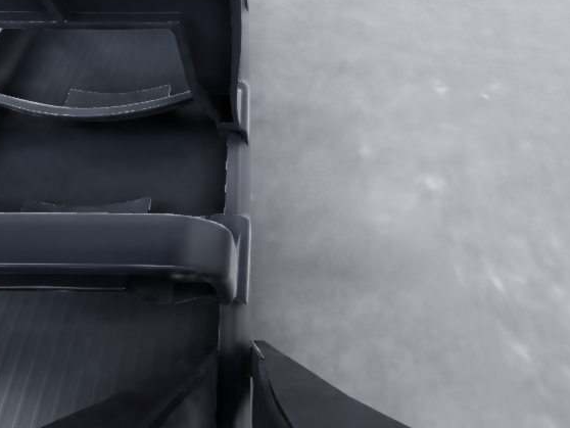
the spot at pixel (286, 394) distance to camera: 4.7 cm.
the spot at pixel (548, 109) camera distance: 22.0 cm.
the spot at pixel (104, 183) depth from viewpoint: 9.7 cm.
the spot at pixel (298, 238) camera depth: 16.0 cm.
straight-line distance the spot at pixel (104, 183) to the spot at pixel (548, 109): 27.3 cm.
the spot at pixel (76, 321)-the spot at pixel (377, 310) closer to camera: The spot at pixel (76, 321).
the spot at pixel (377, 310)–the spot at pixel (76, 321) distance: 12.0 cm.
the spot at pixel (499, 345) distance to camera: 14.9 cm.
